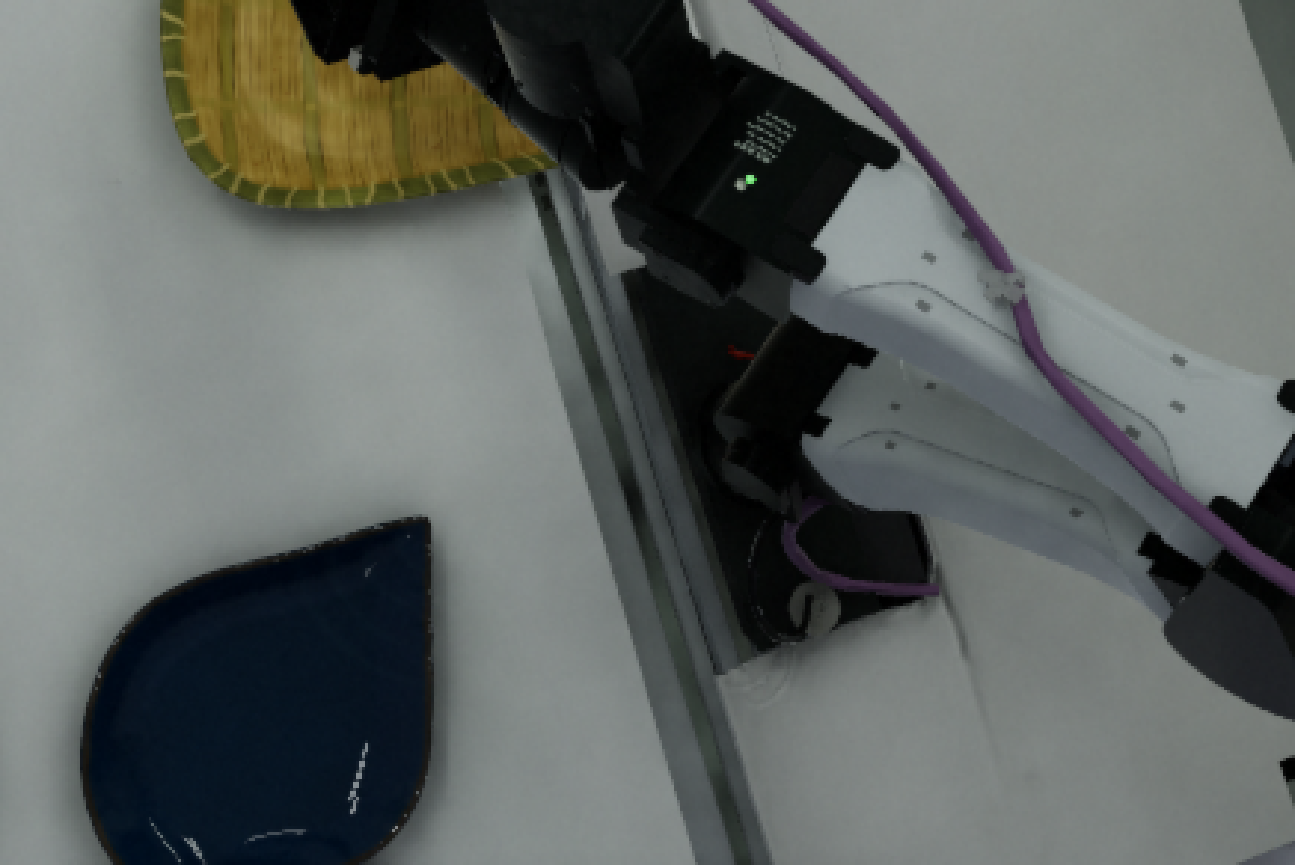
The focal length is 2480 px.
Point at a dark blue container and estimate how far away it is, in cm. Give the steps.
Pixel: (262, 738)
Edge pixels: (92, 689), (432, 689)
Apparent size = 432 - 92 = 340 px
Real size ~ 16.4 cm
Distance from the camera = focal length * real size / apparent size = 2480 * 16.4 / 340 = 119.6 cm
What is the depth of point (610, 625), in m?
1.252
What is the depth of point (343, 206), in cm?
122.2
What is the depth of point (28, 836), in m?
1.171
